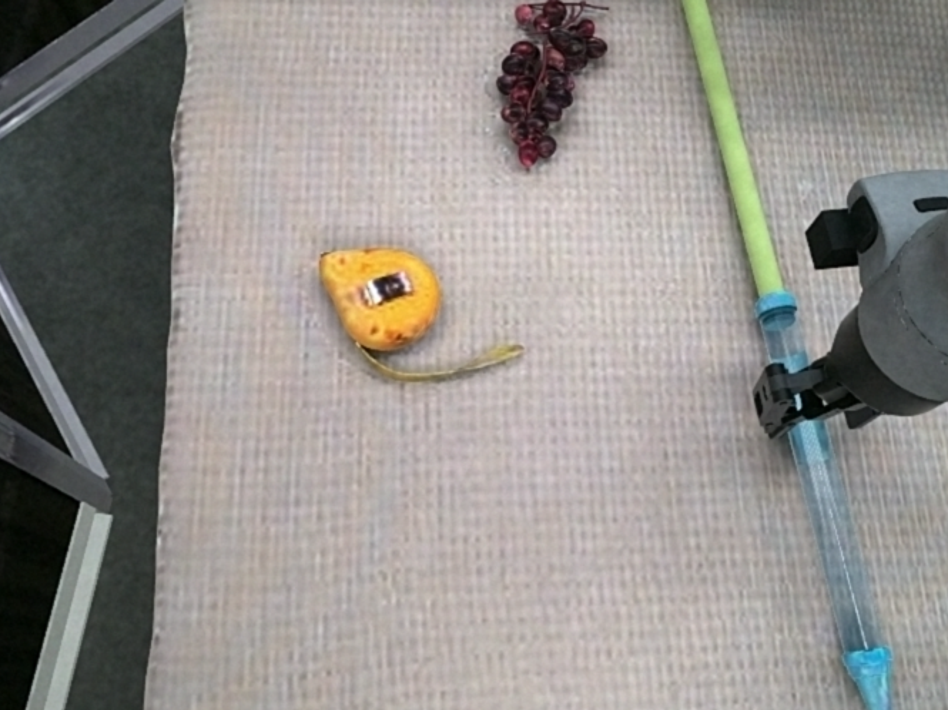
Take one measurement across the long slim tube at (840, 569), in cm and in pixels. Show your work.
True size ≈ 2.7 cm
Endpoints: (824, 575), (863, 563)
Apparent size = sqrt((863 - 824)^2 + (575 - 563)^2) = 41 px
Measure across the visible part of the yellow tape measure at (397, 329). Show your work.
True size ≈ 7.6 cm
Endpoints: (370, 363), (437, 283)
Apparent size = sqrt((437 - 370)^2 + (363 - 283)^2) = 104 px
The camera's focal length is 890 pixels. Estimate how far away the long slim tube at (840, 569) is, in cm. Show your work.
Depth = focal length * true size / apparent size = 890 * 2.7 / 41 = 58.6 cm
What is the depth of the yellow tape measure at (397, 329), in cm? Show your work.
Depth = focal length * true size / apparent size = 890 * 7.6 / 104 = 65.0 cm
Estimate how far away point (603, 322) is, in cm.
68.4
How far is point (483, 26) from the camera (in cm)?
76.0
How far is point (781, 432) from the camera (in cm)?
62.5
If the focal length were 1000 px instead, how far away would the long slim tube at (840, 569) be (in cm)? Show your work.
Depth = focal length * true size / apparent size = 1000 * 2.7 / 41 = 65.9 cm
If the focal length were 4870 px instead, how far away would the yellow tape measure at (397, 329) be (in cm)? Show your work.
Depth = focal length * true size / apparent size = 4870 * 7.6 / 104 = 355.9 cm
